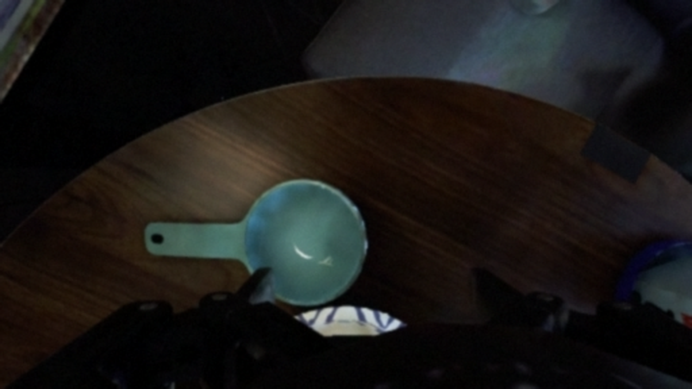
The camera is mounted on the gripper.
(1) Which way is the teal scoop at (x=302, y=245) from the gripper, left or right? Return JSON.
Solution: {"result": "left"}
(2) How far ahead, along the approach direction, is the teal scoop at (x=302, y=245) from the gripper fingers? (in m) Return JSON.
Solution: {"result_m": 0.097}
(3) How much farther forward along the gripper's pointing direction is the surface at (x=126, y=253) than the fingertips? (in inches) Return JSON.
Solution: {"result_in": 3.7}
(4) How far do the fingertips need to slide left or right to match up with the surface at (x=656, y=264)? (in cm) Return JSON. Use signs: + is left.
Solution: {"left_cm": -23.1}
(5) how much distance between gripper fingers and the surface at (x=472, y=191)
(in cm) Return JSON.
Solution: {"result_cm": 14.2}
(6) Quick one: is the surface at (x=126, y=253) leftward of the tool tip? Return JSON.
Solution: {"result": true}
